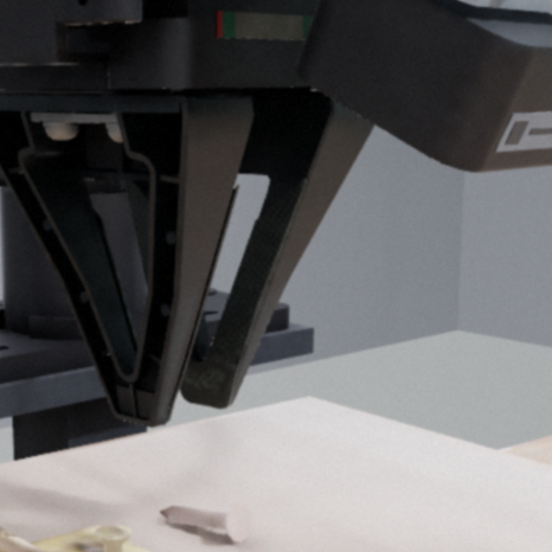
1. How far apart, point to point, are the surface at (305,132) and the surface at (191,505)?
[a] 0.103 metres
[b] 0.159 metres
a
2. Depth reading at the surface at (3,239)?
[a] 0.253 metres
[b] 0.508 metres
b
3. distance from camera to the surface at (3,320)?
[a] 0.822 metres
[b] 0.514 metres
b
4. Which one is more distant from the lens: the surface at (49,274) or the surface at (145,213)?
[a] the surface at (49,274)
[b] the surface at (145,213)
a
5. How much distance lies between the surface at (49,274) and the surface at (145,213), point to point?
[a] 0.092 metres
[b] 0.194 metres
b
6. Say the depth of the surface at (305,132).
[a] 0.076 metres
[b] 0.040 metres
[c] 0.146 metres
[d] 0.280 metres
d
7. What is the direct line distance between the surface at (3,239) and the surface at (3,320)?
[a] 0.006 metres
[b] 0.010 metres
[c] 0.019 metres
[d] 0.034 metres
d
8. So is the surface at (278,220) further from the camera than 0.51 metres, would you say?
[a] Yes
[b] No
b
